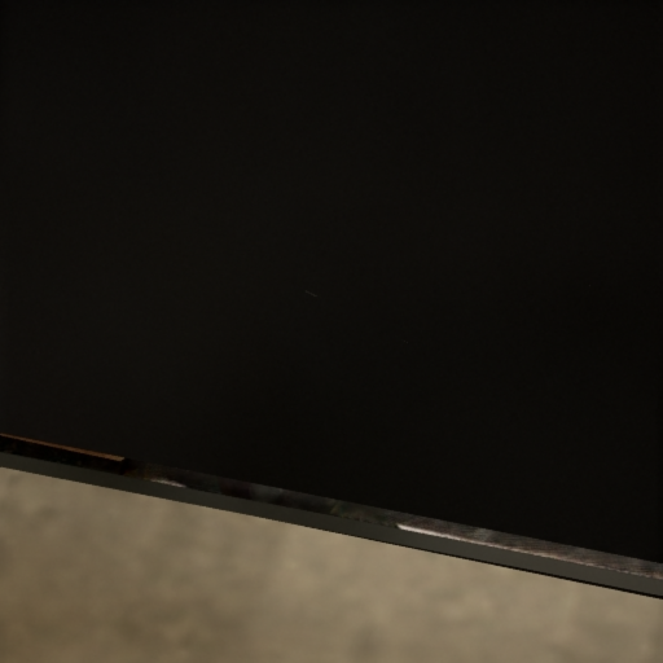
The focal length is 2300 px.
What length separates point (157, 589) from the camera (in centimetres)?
349.8

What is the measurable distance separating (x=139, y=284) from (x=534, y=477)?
419mm

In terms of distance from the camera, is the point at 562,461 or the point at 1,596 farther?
the point at 1,596

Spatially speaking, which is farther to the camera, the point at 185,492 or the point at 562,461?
the point at 185,492

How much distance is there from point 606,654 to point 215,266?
1.59m

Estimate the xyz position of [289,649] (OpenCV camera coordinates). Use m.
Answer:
(-0.063, 0.476, 3.435)

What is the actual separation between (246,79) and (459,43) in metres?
0.19

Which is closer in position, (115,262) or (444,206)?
(444,206)

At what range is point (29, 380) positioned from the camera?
224.0cm

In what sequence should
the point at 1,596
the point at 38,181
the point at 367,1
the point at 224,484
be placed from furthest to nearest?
the point at 1,596 > the point at 224,484 > the point at 38,181 > the point at 367,1

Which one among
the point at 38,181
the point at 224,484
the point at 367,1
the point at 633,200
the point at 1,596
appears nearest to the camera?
the point at 367,1

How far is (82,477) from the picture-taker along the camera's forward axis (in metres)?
2.46

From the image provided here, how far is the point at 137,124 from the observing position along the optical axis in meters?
1.87

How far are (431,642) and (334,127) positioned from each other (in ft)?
5.72

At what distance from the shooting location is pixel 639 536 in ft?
7.24

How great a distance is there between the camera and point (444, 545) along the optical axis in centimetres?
239.5

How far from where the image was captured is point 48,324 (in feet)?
7.05

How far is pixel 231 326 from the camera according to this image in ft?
6.83

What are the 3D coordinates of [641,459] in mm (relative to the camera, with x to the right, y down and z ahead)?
(283, 116, 2095)

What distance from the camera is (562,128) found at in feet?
5.75

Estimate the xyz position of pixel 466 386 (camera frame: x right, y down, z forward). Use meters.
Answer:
(0.122, 0.050, 2.067)

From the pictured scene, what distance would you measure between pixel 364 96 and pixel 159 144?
7.94 inches

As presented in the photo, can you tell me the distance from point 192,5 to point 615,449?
0.62 metres
